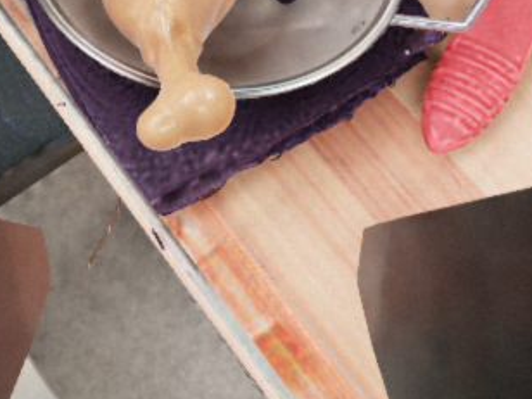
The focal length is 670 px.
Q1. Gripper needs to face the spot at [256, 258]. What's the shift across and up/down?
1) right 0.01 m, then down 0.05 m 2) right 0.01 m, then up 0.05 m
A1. 1

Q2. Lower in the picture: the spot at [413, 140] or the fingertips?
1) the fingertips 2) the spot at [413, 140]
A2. 1

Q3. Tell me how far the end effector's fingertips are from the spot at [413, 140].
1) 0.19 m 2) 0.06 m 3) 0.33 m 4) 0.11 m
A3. 4

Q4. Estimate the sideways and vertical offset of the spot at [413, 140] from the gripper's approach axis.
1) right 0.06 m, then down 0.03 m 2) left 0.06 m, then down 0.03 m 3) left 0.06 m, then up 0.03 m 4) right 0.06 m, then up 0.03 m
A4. 1

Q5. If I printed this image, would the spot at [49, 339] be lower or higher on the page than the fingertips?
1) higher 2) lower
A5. 2

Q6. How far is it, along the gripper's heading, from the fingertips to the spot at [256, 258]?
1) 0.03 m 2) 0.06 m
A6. 2

